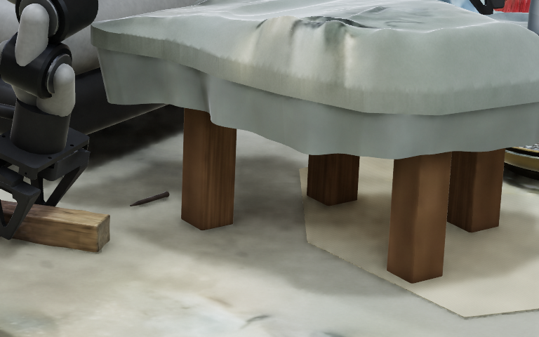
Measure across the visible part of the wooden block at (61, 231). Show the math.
Actual size: about 4.3 cm
Edges: (59, 247), (65, 208)
Size in the image = sqrt((65 - 59)^2 + (247 - 208)^2) = 39 px
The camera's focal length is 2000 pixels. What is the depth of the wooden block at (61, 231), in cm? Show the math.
Depth = focal length * actual size / size in the image = 2000 * 4.3 / 39 = 220.5 cm
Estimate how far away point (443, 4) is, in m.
2.005
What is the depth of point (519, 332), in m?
1.899
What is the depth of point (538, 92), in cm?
193.1
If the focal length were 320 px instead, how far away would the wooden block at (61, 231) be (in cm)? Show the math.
Depth = focal length * actual size / size in the image = 320 * 4.3 / 39 = 35.3 cm
